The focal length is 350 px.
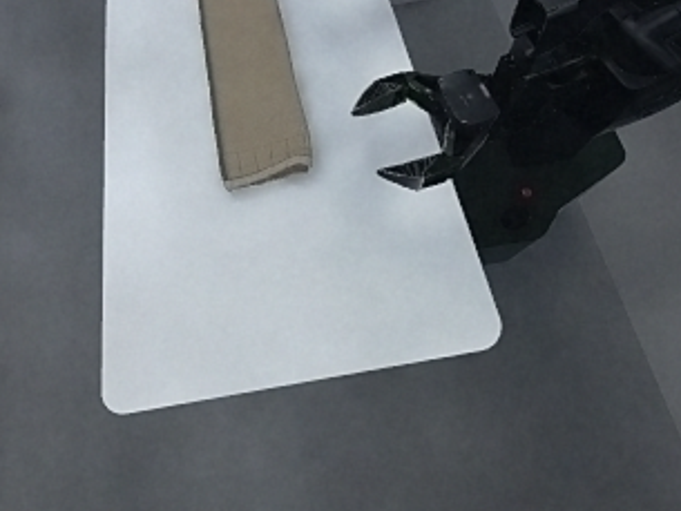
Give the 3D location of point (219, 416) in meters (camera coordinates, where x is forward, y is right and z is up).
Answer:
(1.199, -0.458, -0.585)

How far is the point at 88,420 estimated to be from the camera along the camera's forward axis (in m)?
1.193

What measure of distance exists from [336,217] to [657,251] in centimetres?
136.1

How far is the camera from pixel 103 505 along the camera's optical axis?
3.613ft

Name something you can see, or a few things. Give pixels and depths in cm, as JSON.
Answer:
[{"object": "long tan slab", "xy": [269, 101], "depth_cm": 65.1}]

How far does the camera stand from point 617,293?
1.332 meters

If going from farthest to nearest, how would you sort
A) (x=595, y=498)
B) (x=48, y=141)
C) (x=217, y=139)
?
1. (x=48, y=141)
2. (x=595, y=498)
3. (x=217, y=139)

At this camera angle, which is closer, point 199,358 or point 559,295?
point 199,358

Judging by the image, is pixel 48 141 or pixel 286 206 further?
pixel 48 141

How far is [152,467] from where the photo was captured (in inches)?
44.97

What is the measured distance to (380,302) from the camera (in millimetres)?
532

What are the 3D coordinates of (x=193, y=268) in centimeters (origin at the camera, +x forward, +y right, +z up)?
(55.0, -25.2, -2.3)

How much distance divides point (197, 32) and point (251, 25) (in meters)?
0.121

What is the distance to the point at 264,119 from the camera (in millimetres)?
639

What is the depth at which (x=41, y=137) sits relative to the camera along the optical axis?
1.636 metres

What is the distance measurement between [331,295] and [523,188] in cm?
83.0

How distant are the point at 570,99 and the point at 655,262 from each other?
3.988ft

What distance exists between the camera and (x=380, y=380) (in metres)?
1.239
